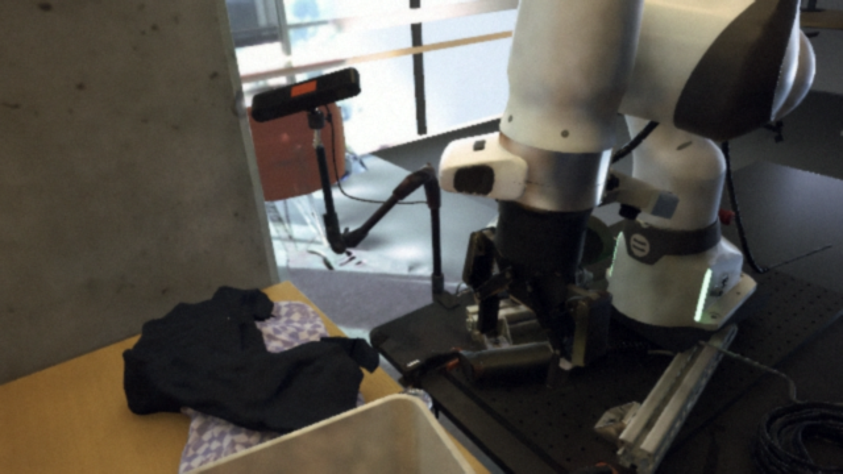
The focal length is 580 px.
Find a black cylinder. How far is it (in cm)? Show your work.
Position in the image: (515, 362)
Edges: (504, 346), (508, 380)
Span in pixels = √((508 - 504)² + (380 - 346)²) = 34 px
Actual span ≈ 4.6 cm
Depth = focal length · actual span / span in pixels = 580 · 4.6 / 34 = 78.5 cm
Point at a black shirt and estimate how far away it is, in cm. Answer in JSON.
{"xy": [227, 346], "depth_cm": 76.5}
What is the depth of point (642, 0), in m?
0.376
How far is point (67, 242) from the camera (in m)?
0.854
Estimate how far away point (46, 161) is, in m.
0.805
